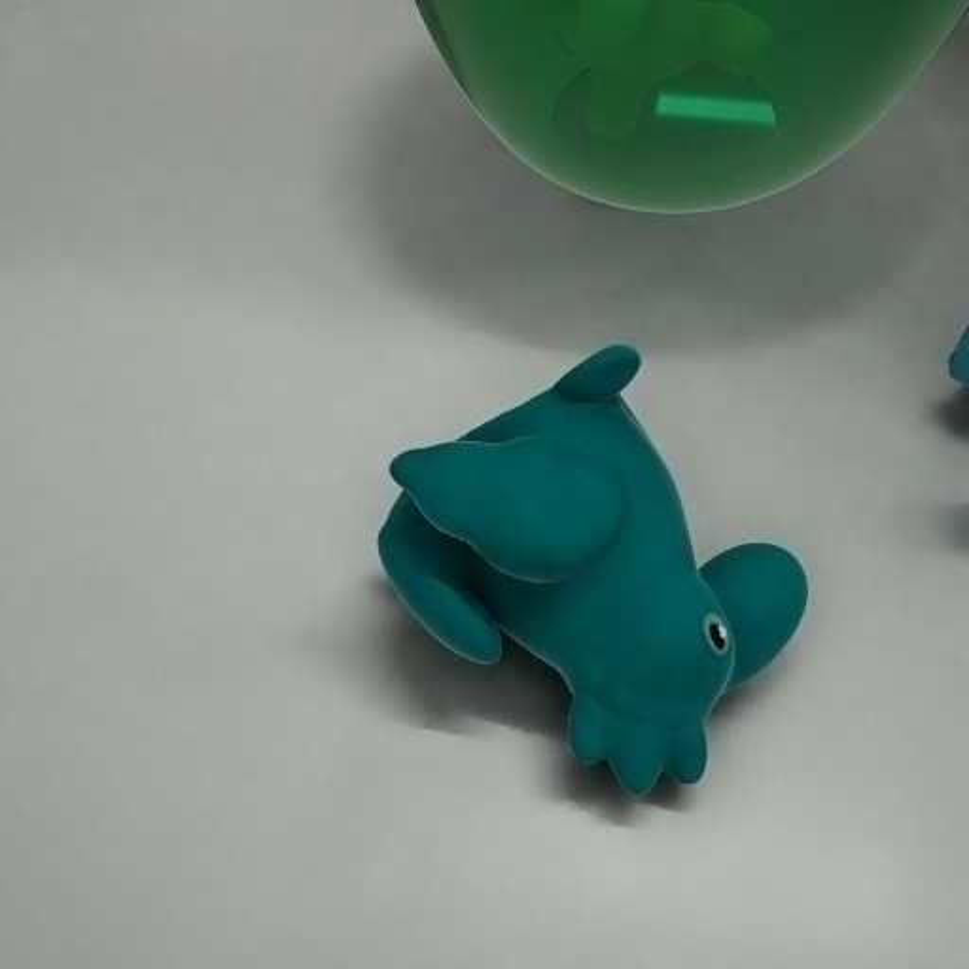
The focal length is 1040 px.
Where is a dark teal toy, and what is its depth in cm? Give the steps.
Position in the image: (489, 506)
Endpoints: (480, 424), (705, 718)
Span in pixels = sqrt((705 - 480)^2 + (718 - 424)^2) = 370 px
Physical span ≈ 6.5 cm
Depth = focal length * physical span / span in pixels = 1040 * 6.5 / 370 = 18.3 cm
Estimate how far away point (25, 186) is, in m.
0.303
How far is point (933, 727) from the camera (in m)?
0.198
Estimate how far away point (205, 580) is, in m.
0.225
